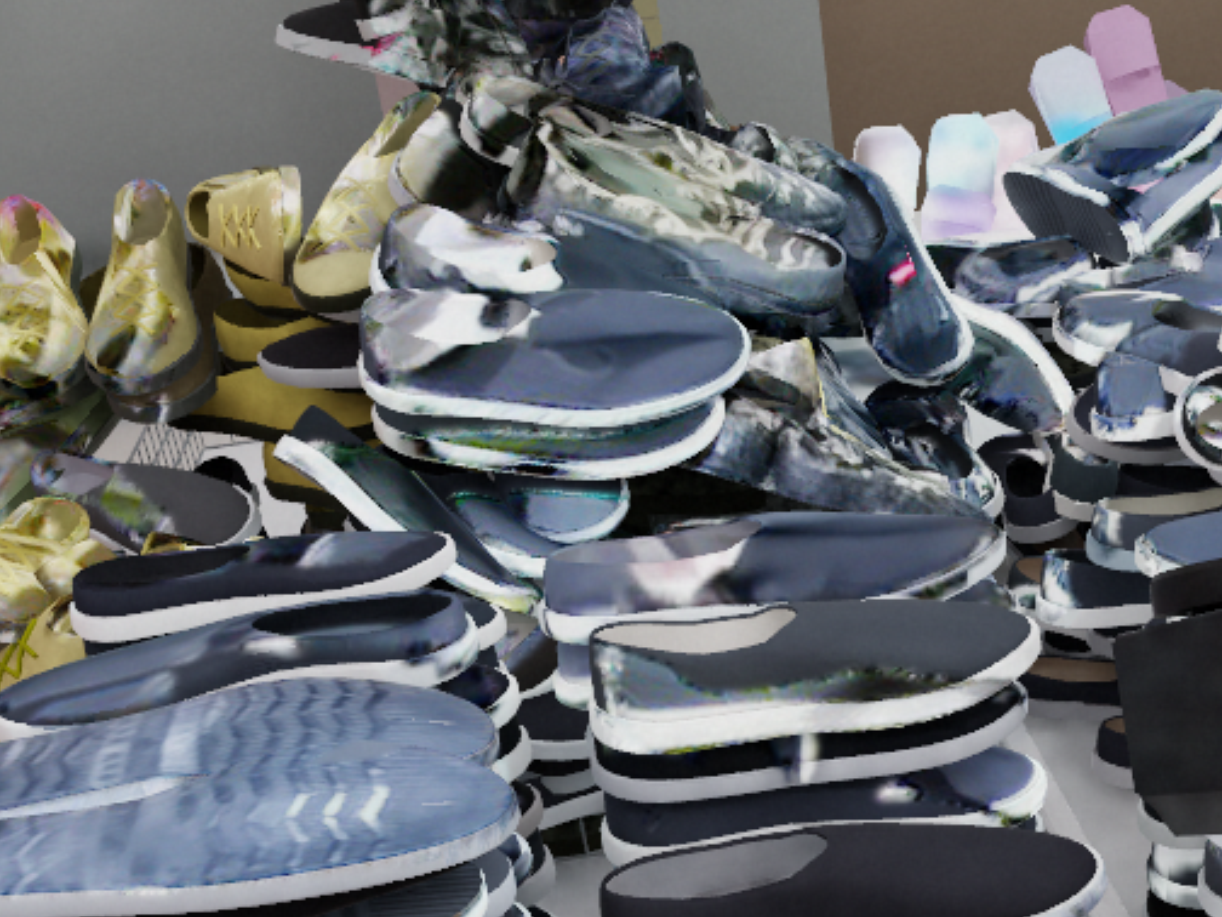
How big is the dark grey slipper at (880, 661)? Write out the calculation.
Real size ≈ 25.6 cm
Edges: (591, 693), (1039, 645)
Size in the image = √((1039 − 591)² + (693 − 645)²) = 451 px
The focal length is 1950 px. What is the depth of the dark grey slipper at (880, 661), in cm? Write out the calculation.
Depth = focal length × real size / size in the image = 1950 × 25.6 / 451 = 110.7 cm
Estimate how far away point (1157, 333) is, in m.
1.475
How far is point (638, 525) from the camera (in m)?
1.955
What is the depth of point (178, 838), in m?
0.816
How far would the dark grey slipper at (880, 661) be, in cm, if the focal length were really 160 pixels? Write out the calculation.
Depth = focal length × real size / size in the image = 160 × 25.6 / 451 = 9.1 cm
